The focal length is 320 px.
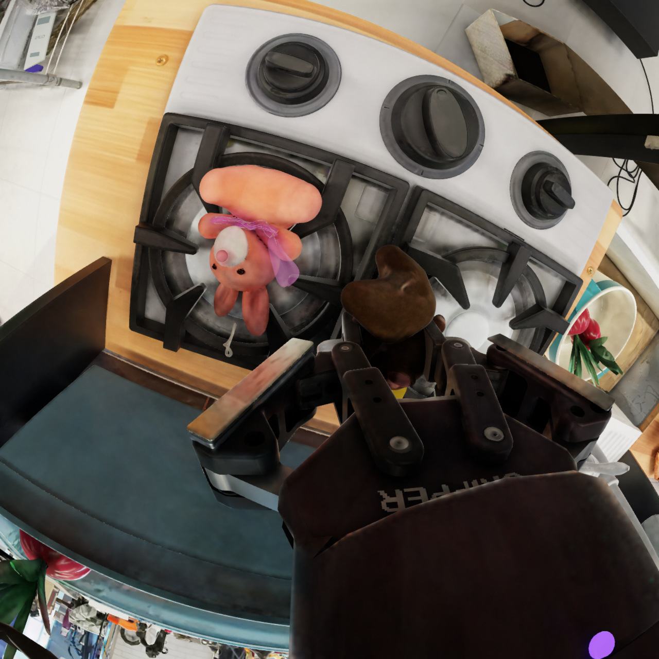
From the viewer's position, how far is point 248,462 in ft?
0.25

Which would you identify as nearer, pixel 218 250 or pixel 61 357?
pixel 218 250

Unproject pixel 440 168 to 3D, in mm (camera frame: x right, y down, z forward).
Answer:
(59, -85, 149)

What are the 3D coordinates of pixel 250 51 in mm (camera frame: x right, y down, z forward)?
(-41, -146, 122)

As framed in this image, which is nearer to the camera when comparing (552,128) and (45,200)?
(552,128)

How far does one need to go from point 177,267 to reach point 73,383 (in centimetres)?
9.5

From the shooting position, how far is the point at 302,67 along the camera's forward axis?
0.370 feet

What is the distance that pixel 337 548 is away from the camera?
0.141 ft

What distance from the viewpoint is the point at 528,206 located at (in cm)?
15.7

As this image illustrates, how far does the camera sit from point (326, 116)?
0.14 m

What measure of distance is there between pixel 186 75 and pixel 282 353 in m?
0.16

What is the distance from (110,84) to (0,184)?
3.659 ft

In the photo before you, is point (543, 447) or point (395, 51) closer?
point (543, 447)

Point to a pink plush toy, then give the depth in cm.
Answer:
[256, 243], 14.1 cm

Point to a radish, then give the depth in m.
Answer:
(575, 355), 0.274 m

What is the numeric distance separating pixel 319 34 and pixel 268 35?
0.03 metres

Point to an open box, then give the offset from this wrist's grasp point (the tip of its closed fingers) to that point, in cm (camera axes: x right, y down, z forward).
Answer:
[488,36], offset (31.7, -63.6, 26.3)

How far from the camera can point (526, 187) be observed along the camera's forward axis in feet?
0.49

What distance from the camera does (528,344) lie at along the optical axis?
0.21 meters

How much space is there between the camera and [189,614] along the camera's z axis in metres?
0.13
